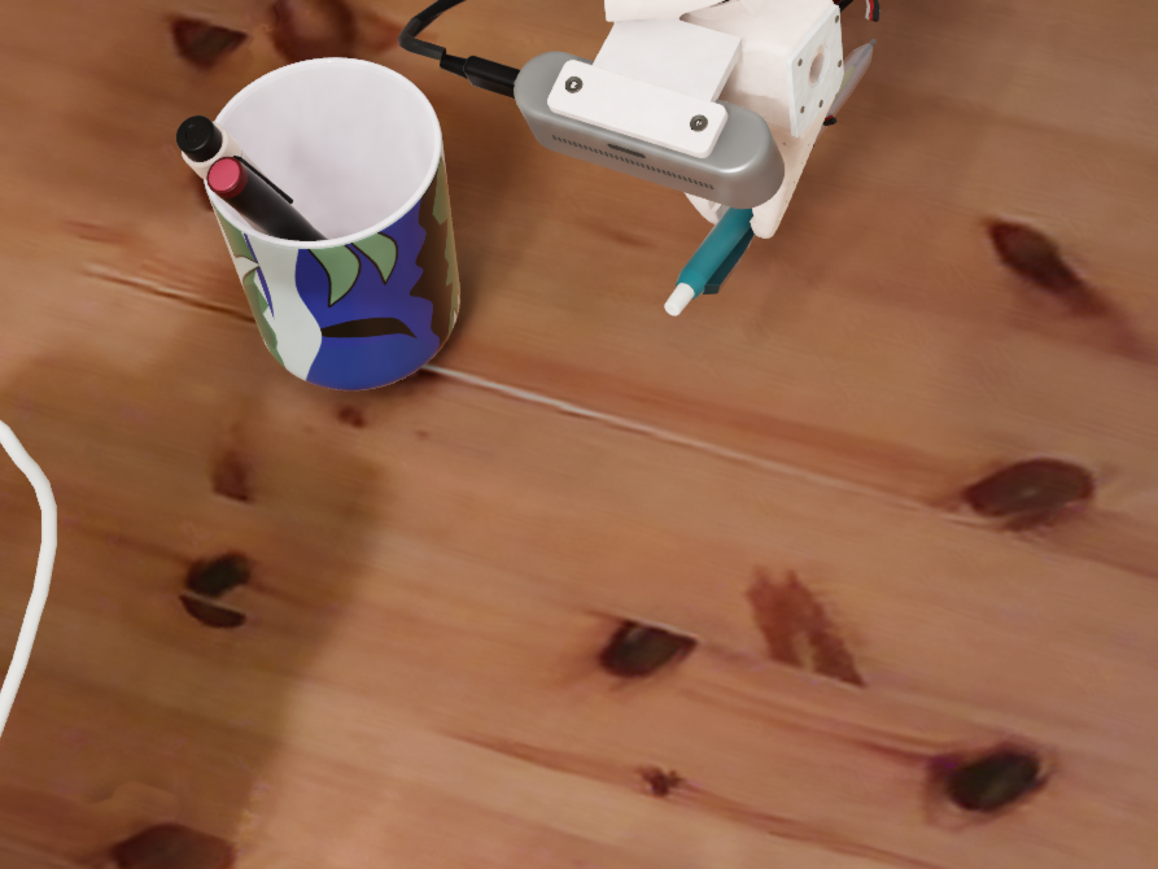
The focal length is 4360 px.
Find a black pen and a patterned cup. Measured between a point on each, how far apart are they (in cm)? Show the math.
Black pen: pixel (235, 188), depth ~ 142.7 cm
Patterned cup: pixel (355, 284), depth ~ 147.3 cm
Offset in the image plane ~ 4.8 cm
Depth offset = 147.3 - 142.7 = 4.6 cm
Total distance = sqrt(offset in the image plane**2 + depth offset**2) = sqrt(4.8**2 + 4.6**2) = 6.6 cm
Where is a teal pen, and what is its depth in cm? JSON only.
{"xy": [735, 241], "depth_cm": 146.7}
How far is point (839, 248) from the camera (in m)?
1.553
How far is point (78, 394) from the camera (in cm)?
155.6
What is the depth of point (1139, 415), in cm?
149.5
